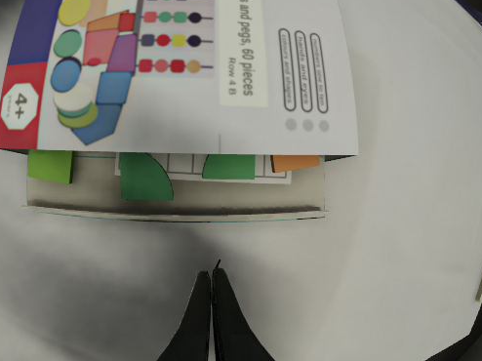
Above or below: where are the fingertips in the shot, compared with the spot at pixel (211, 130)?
Below.
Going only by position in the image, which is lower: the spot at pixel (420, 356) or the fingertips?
The spot at pixel (420, 356).
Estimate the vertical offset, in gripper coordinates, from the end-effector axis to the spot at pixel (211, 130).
Up: 4.8 cm.
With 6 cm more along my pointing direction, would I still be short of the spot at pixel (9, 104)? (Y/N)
N.
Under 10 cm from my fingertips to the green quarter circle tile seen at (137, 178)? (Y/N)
Y.
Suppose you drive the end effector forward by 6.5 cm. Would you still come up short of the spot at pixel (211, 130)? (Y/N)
N.
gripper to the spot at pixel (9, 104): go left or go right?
Left.
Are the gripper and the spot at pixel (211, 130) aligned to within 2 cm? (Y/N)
N.
